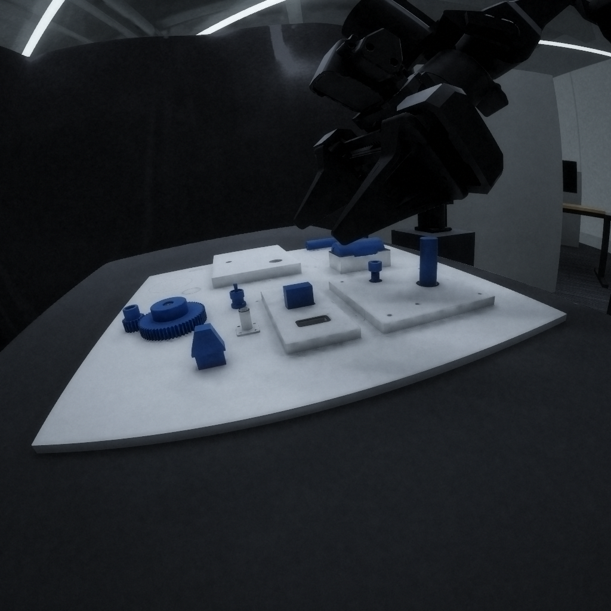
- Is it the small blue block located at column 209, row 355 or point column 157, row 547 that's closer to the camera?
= point column 157, row 547
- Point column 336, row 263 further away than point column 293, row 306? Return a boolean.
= true
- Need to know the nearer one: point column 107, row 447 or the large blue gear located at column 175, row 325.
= point column 107, row 447
